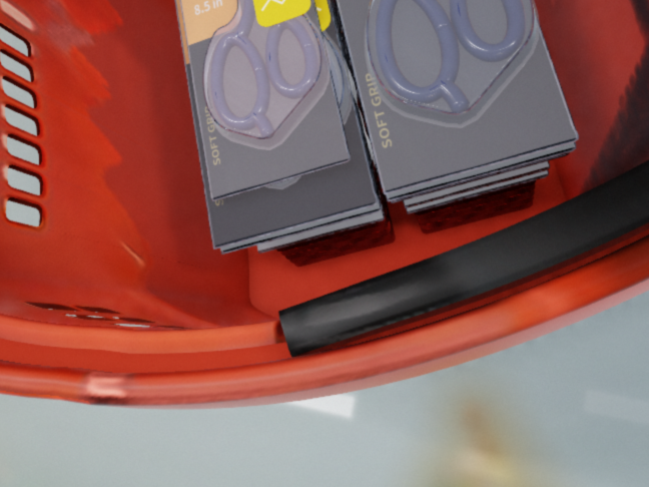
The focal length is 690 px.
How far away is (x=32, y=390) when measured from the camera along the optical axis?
0.573 ft

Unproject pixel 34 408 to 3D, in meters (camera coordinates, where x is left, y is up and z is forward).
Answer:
(0.264, -0.150, 0.610)

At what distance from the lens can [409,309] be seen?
163 mm

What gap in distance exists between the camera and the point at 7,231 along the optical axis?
0.305 metres

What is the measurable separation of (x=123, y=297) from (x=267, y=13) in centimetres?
17.7

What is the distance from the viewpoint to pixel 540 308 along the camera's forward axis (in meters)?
0.151

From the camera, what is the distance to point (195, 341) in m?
0.187

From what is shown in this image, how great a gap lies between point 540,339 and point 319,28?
28.5 centimetres

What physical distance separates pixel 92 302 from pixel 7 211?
1.397 ft

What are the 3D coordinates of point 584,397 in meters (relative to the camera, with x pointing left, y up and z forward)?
(-0.183, -0.109, 0.511)

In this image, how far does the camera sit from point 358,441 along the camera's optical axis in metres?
0.539

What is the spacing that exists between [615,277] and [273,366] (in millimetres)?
76

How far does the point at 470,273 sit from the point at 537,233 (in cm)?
1.7

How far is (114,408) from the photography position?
1.943ft

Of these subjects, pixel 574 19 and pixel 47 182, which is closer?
pixel 47 182

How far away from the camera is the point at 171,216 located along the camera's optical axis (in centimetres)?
44.7

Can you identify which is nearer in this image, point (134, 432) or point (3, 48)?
point (3, 48)

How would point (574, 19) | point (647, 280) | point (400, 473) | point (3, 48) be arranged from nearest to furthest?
1. point (647, 280)
2. point (3, 48)
3. point (574, 19)
4. point (400, 473)

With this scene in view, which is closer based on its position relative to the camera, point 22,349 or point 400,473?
point 22,349

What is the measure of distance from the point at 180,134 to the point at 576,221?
14.92 inches

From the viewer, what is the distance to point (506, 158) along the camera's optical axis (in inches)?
13.73

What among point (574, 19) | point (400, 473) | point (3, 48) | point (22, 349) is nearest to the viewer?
point (22, 349)

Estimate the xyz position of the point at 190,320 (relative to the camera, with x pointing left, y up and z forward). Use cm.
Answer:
(6.9, -3.9, 35.0)
